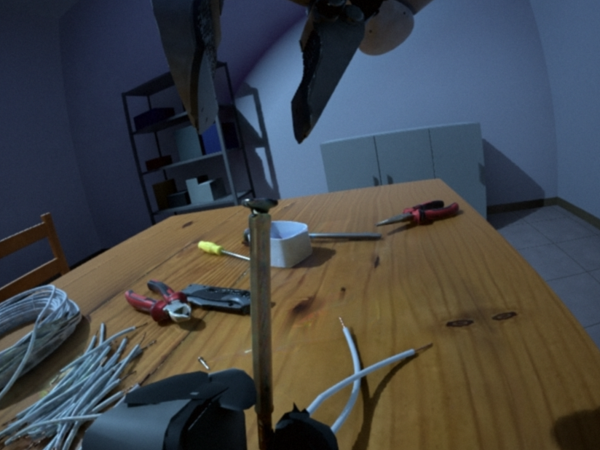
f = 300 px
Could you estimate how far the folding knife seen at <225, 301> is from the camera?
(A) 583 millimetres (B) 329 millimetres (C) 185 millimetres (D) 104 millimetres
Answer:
B
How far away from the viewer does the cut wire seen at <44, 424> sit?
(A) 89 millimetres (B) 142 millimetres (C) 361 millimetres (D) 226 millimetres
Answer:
B
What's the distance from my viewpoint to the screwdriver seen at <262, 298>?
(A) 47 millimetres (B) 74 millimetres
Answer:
B
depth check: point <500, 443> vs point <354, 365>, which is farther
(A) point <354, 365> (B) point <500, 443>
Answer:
A
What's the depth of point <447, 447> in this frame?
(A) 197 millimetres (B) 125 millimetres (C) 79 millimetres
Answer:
B
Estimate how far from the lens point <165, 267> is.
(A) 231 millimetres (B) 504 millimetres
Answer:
B
